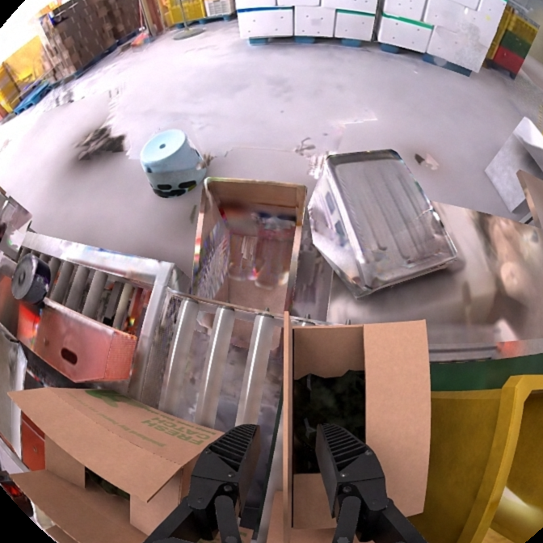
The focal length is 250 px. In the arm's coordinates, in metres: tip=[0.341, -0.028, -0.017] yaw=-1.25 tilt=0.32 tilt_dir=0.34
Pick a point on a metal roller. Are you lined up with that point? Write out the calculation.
Metal roller: at (171, 385)
Spot straight below the gripper: (288, 429)
Gap right in the image ≈ -0.152 m
Gap up in the image ≈ 0.013 m
Image right, in the arm's axes = (cos(yaw), sin(yaw)) = (cos(-1.25), sin(-1.25)) = (0.315, -0.949)
Image up, in the arm's axes = (-sin(yaw), cos(yaw)) = (0.949, 0.315)
Move = gap right × image right + gap up × image up = -0.152 × (0.315, -0.949) + 0.013 × (0.949, 0.315) = (-0.036, 0.148) m
New position = tip + move = (0.341, -0.028) + (-0.036, 0.148) = (0.305, 0.120) m
Distance to move = √((-0.036)² + 0.148²) = 0.152 m
Lined up (within 0.02 m)? 0.152 ≥ 0.02, so no
